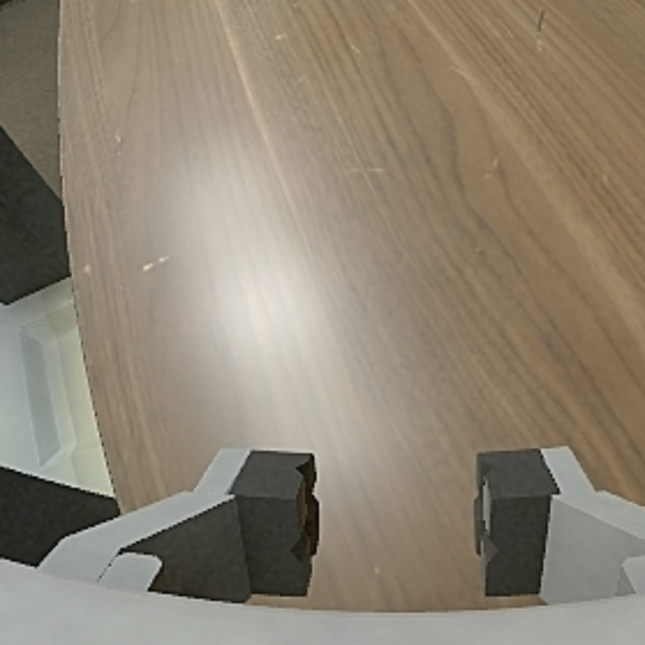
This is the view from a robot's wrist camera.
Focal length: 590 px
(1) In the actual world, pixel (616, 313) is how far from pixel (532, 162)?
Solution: 8.0 cm
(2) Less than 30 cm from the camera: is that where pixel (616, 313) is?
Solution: yes
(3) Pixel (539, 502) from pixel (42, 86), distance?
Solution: My estimate is 195.9 cm.
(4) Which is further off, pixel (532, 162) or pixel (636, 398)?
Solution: I'd go with pixel (532, 162).
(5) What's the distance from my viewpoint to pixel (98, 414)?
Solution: 23.2 cm, roughly.
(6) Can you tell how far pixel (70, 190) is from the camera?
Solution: That's 28.0 cm.
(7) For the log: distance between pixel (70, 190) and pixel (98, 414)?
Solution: Estimated: 12.0 cm.
